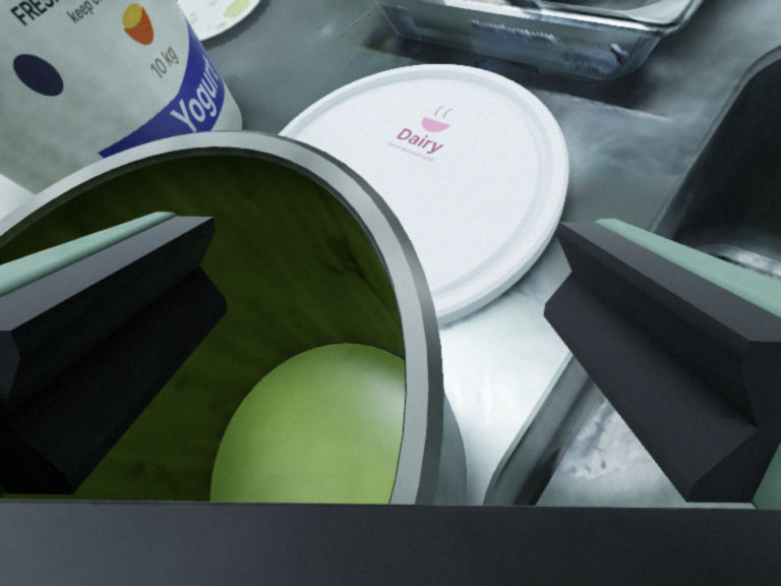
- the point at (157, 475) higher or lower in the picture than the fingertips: Lower
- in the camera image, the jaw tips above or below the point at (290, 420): Above
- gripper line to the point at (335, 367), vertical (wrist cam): 131 mm down
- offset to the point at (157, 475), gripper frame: 131 mm to the left / 156 mm down / 81 mm forward
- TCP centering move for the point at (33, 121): 259 mm to the left / 27 mm up
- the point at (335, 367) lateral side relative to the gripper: Left
